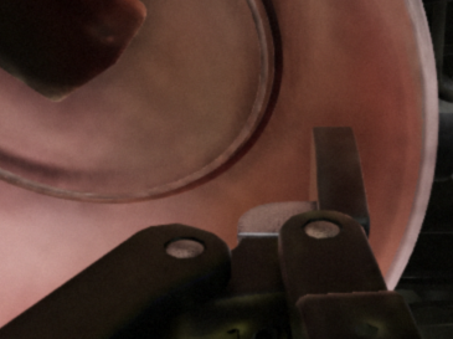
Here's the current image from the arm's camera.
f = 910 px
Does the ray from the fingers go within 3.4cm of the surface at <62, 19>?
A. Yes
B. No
B

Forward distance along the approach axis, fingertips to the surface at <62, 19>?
7mm.

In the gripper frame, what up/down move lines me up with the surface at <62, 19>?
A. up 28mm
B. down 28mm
A

